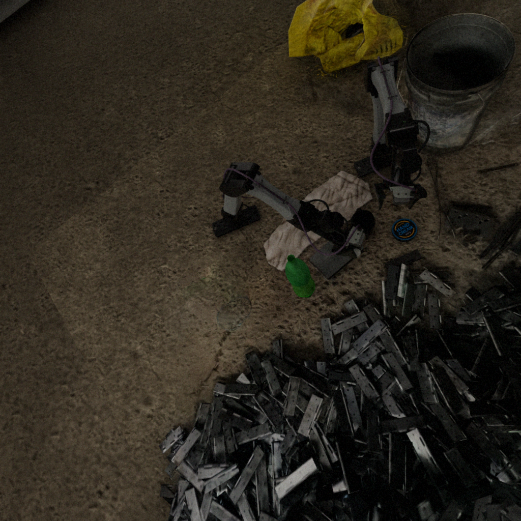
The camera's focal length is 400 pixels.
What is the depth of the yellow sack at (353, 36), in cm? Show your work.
Physical span ~ 49.5 cm
Edge pixels: (288, 36), (402, 36)
Apparent span = 402 - 288 = 114 px
Depth = focal length * physical span / apparent span = 400 * 49.5 / 114 = 173.7 cm
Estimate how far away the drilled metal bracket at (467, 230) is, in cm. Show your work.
Physical span ~ 11.6 cm
Edge pixels: (465, 242), (472, 211)
Apparent span = sqrt((472 - 465)**2 + (242 - 211)**2) = 32 px
Depth = focal length * physical span / apparent span = 400 * 11.6 / 32 = 145.0 cm
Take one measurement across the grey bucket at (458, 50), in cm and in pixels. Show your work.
Physical span ~ 29.5 cm
Edge pixels: (405, 57), (490, 99)
Apparent span = sqrt((490 - 405)**2 + (99 - 57)**2) = 95 px
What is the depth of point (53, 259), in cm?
179.8
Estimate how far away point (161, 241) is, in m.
1.691
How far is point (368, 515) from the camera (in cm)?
108.8
